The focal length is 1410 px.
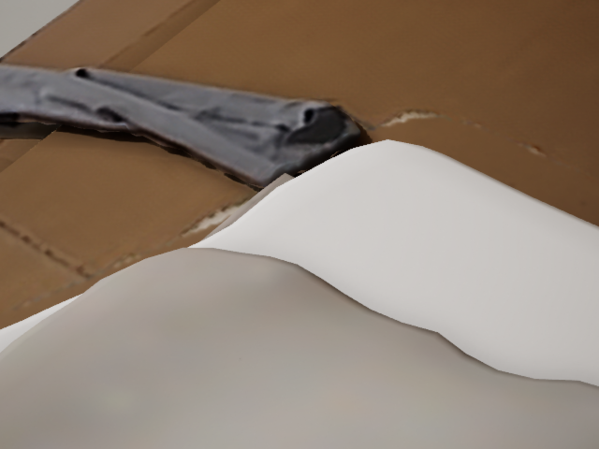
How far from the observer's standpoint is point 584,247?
20.85 inches

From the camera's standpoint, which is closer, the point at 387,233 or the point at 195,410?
the point at 195,410

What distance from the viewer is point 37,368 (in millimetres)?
476

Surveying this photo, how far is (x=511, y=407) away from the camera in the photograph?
18.18 inches

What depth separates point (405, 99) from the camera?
0.70 m

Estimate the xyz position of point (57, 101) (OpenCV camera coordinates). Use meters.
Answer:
(-0.117, -0.060, 0.683)

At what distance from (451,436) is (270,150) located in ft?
0.76

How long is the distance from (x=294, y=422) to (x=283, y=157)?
0.21 metres

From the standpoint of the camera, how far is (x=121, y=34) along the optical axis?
756 millimetres

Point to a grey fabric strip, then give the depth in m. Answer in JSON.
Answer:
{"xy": [214, 123], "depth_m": 0.668}

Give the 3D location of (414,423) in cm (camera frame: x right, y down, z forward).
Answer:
(3.7, 6.5, 45.8)

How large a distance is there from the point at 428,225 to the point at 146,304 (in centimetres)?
11.5

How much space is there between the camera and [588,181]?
0.66 meters

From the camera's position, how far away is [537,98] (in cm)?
70.1

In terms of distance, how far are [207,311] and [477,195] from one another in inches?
4.88

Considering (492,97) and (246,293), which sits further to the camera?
(492,97)

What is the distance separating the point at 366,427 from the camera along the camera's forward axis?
457 mm

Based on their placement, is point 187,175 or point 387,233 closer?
point 387,233
